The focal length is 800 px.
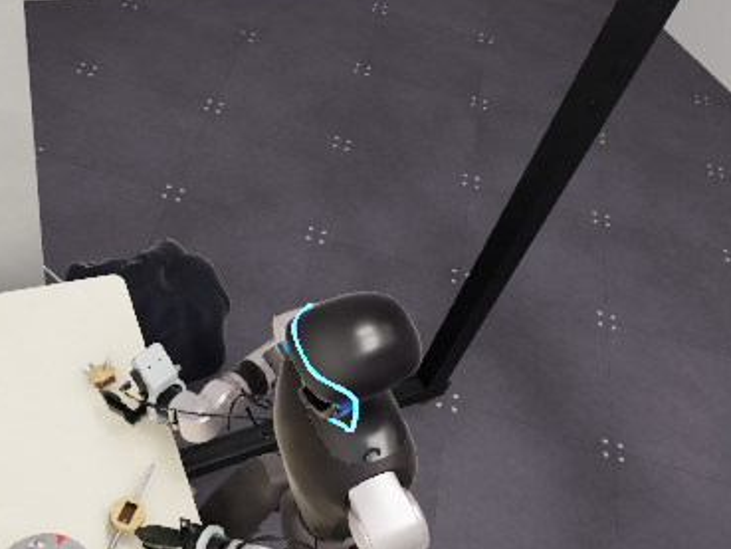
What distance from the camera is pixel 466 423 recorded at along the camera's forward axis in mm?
2349

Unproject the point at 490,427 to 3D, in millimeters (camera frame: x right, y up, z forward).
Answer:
(353, -441, 2363)

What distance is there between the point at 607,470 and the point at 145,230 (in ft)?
5.102

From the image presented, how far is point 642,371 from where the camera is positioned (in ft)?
8.733

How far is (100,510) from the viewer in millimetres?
1126

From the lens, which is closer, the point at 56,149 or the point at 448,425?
the point at 448,425

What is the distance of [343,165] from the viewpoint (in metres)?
2.942

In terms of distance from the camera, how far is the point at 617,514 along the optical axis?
228.7 centimetres

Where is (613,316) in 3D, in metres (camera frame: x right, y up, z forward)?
(0.812, -0.141, 2.790)

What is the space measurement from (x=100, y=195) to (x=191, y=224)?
31.7 cm

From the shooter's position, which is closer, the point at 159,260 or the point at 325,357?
the point at 325,357

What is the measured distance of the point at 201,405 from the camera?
3.657ft

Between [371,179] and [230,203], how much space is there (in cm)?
54.8

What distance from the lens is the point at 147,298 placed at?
6.503 ft

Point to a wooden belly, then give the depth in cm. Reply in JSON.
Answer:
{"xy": [127, 508], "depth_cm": 111.4}

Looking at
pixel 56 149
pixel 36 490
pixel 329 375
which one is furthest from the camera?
pixel 56 149

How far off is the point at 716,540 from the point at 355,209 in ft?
4.798

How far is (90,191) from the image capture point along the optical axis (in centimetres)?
254.3
